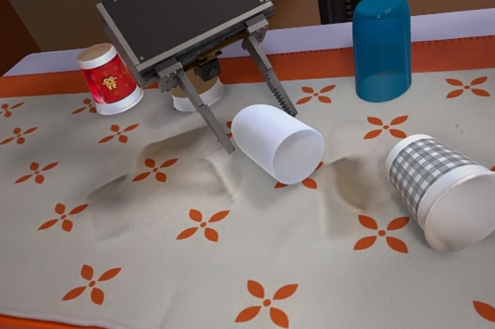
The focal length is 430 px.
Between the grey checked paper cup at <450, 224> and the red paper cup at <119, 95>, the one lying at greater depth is the red paper cup.
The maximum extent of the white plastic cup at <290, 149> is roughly 101 millimeters.
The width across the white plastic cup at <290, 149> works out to 59 millimeters.
